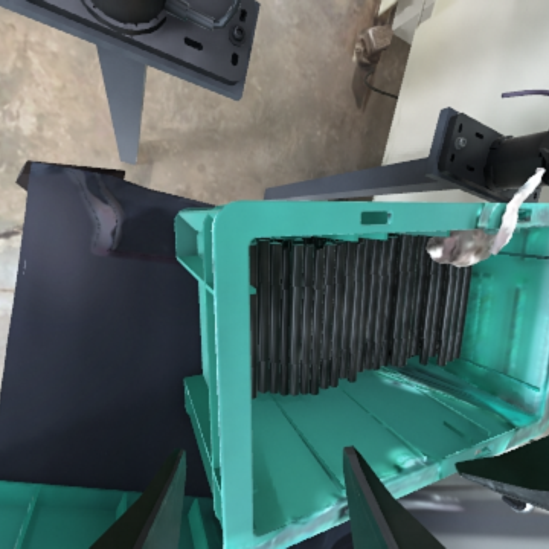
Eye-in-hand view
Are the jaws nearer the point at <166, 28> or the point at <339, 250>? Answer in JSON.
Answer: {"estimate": "point at <339, 250>"}
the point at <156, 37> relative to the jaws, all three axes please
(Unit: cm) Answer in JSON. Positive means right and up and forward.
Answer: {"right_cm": -8.4, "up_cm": 25.7, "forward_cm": 13.2}
